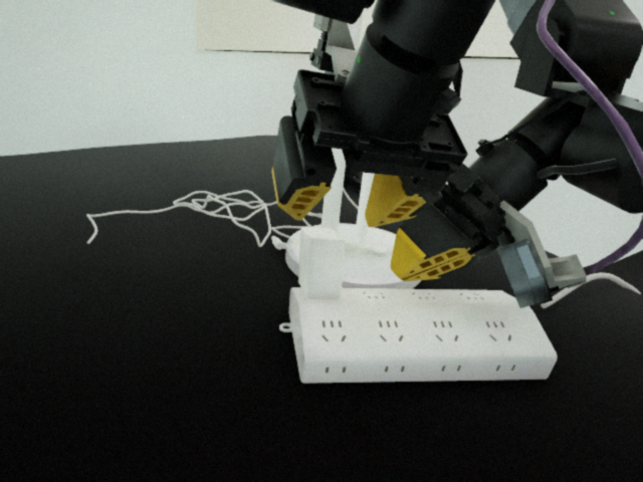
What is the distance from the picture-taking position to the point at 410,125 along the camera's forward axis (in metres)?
0.32

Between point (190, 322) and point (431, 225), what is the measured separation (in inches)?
8.64

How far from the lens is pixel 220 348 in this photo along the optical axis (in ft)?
1.45

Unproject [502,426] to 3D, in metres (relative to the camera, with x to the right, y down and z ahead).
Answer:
(0.129, 0.132, 0.393)

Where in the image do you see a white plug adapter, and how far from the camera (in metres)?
(312, 258), 0.448 metres

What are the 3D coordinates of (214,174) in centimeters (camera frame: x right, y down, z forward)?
(-16.3, -10.2, 83.9)

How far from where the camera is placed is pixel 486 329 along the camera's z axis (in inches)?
17.47

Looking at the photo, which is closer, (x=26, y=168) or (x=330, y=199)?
(x=330, y=199)

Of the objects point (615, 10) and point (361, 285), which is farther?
point (361, 285)

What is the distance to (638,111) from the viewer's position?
0.37 meters

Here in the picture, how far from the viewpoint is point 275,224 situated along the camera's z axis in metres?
0.69

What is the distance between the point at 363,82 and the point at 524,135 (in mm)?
198

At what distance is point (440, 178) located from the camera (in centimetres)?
34.9

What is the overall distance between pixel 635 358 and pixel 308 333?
29.9cm

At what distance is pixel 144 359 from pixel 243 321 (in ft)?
0.30

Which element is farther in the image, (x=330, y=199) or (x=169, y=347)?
(x=330, y=199)

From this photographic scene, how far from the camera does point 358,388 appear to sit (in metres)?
0.41

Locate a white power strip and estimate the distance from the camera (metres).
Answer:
(340, 350), 0.407 metres

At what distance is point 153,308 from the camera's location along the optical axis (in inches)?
19.13
